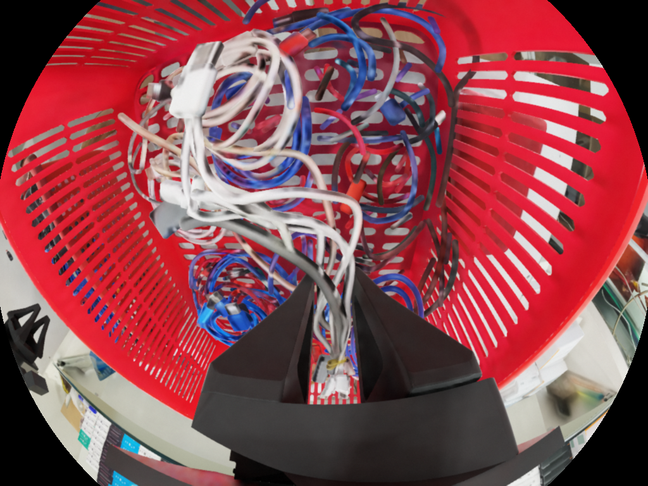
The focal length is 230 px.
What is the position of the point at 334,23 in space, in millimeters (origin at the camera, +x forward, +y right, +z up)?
(71, 5, 104)

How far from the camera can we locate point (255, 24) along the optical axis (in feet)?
0.287

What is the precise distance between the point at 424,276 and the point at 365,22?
164mm

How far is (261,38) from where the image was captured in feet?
0.242

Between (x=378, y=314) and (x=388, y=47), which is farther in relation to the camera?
(x=388, y=47)

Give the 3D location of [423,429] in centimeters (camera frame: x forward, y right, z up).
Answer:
(3.1, 2.0, -3.7)

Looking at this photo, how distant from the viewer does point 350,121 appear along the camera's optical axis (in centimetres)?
10.4

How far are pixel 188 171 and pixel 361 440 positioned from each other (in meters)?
0.095

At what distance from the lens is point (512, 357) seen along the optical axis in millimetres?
66

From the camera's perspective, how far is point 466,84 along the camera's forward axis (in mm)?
84

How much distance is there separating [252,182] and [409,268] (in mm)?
150

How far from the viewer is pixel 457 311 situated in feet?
0.384

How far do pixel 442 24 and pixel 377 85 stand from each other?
59 mm

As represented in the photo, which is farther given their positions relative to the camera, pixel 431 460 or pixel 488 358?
pixel 488 358

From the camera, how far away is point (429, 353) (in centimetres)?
4.4

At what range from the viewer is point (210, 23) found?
0.331m

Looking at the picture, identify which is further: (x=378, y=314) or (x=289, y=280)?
(x=289, y=280)
